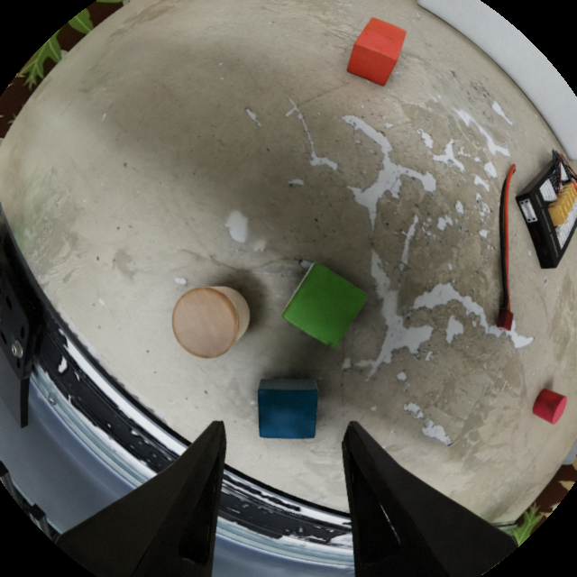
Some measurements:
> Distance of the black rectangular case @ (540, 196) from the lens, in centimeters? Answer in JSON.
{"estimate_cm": 10.3}
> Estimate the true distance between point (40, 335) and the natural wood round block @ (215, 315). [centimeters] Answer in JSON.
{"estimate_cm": 18.2}
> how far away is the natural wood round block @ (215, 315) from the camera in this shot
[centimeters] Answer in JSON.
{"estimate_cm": 9.0}
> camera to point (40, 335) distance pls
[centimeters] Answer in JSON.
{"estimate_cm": 11.7}
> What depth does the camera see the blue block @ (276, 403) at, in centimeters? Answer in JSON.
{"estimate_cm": 10.6}
